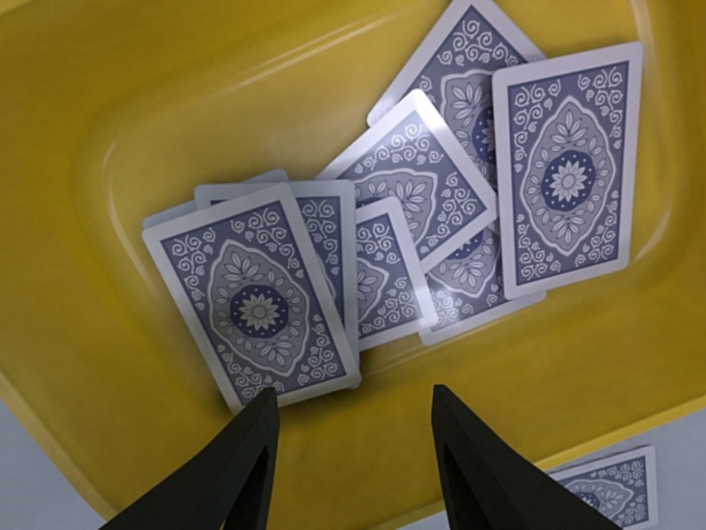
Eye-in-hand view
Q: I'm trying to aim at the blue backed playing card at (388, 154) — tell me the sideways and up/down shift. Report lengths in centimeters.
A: Right 1.2 cm, up 5.9 cm
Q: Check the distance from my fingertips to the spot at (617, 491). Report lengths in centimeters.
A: 18.9 cm
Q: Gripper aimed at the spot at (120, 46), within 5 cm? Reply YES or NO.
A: NO
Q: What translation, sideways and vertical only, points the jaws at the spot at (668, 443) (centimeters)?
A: Right 16.5 cm, down 8.7 cm
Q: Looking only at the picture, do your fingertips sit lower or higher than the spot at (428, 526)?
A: Higher
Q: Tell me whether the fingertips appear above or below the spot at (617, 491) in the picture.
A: Above
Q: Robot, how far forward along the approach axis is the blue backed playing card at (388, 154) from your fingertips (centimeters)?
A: 6.1 cm
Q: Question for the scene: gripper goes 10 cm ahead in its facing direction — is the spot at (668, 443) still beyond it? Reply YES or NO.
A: NO
